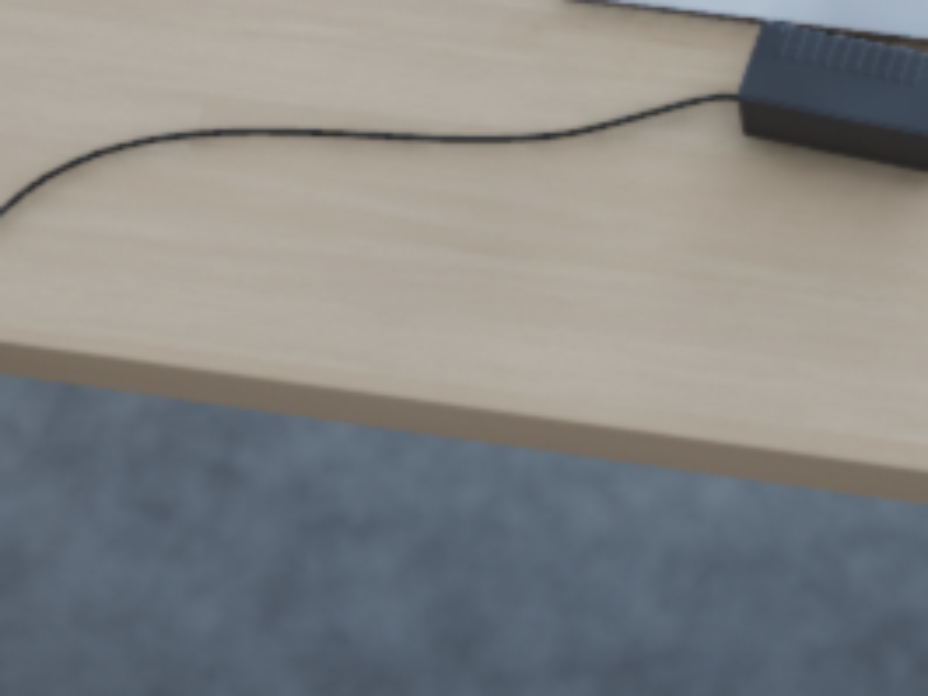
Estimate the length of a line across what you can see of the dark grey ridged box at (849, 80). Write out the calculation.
True size ≈ 7.0 cm
Opposite edges: (835, 153), (858, 38)
Size in the image = √((858 − 835)² + (153 − 38)²) = 117 px
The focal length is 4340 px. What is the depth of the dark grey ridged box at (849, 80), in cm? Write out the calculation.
Depth = focal length × true size / size in the image = 4340 × 7.0 / 117 = 259.7 cm
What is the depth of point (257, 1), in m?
2.679
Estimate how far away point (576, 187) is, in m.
2.587
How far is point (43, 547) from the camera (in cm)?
332.0
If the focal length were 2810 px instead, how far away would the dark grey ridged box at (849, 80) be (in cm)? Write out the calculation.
Depth = focal length × true size / size in the image = 2810 × 7.0 / 117 = 168.1 cm
